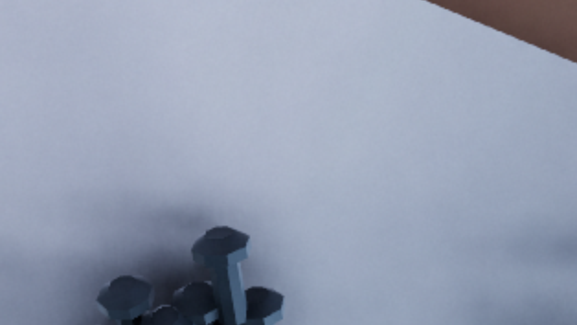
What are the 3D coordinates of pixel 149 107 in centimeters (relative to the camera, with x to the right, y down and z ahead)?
(-1.2, -0.5, 8.6)

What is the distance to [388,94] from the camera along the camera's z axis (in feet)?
0.284

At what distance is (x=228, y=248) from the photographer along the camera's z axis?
8.8 cm

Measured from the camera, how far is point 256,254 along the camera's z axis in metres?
0.096

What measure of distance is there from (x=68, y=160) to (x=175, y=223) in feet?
0.039

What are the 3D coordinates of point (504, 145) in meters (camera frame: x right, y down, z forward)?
(0.019, -0.001, 0.090)

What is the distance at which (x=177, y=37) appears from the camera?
0.082 meters

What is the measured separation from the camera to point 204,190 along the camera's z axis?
0.299 ft

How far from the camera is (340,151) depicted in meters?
0.090

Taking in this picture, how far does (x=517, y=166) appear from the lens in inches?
3.60

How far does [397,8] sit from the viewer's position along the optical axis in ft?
0.269

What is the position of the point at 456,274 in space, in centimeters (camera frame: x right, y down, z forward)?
(1.7, 1.1, 9.8)

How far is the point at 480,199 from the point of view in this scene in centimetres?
9.3

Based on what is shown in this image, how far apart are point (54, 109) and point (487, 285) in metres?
0.046
